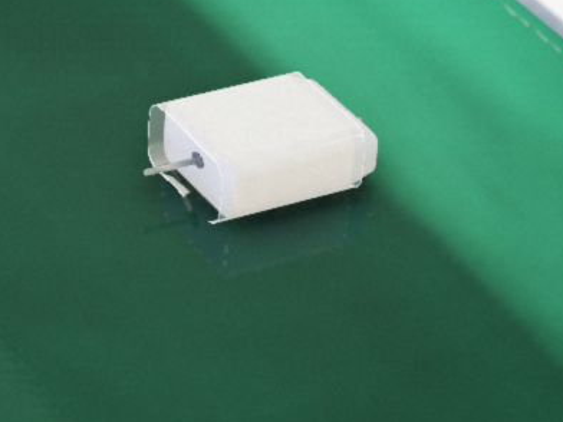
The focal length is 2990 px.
Measured from the camera, the white rounded box at [292, 132] is 32.7 inches away.
The camera is separated from the spot at [32, 50] by 35.4 inches.
From the viewpoint of this photo, the spot at [101, 82] is 34.9 inches away.
The distance between the camera and the spot at [474, 104] comes out to 35.1 inches.
